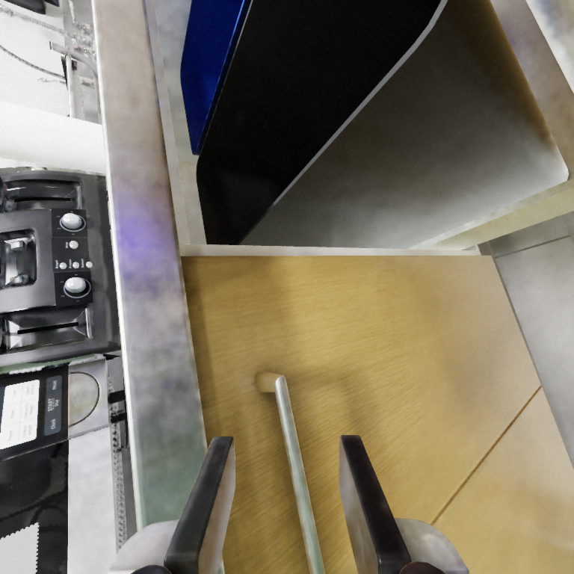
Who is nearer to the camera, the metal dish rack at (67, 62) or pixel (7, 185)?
pixel (7, 185)
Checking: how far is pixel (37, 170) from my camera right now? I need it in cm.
33 cm
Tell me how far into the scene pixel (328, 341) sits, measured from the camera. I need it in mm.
251 mm
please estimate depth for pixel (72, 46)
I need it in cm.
88 cm
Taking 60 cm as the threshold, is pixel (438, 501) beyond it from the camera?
nope
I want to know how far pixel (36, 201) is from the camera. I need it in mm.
329 mm
